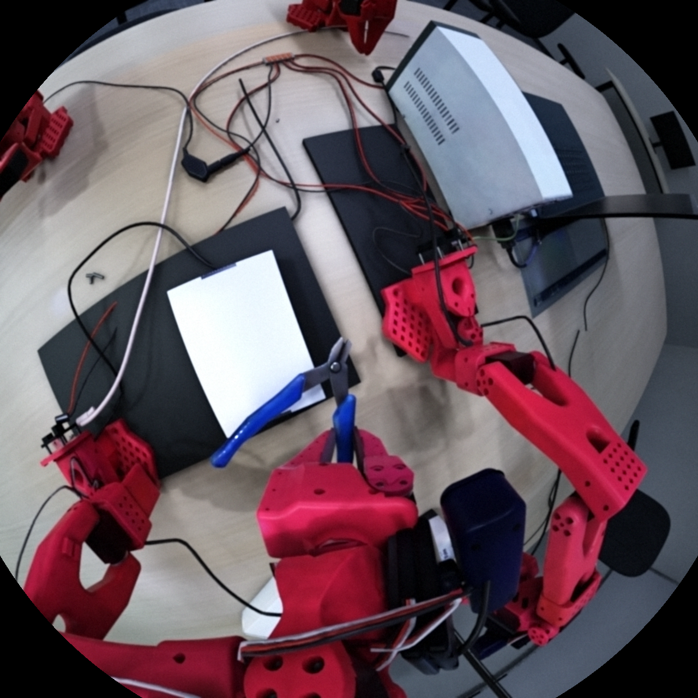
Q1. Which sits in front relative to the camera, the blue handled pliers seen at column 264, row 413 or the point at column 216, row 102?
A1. the blue handled pliers seen at column 264, row 413

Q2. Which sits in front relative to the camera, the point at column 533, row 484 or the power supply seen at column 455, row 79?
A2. the power supply seen at column 455, row 79

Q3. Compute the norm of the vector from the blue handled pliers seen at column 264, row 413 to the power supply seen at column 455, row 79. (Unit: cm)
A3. 34.0 cm

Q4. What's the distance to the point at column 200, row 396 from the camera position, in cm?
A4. 23.3 cm

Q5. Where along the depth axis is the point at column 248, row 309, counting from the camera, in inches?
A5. 8.2 in

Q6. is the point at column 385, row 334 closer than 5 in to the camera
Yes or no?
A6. no

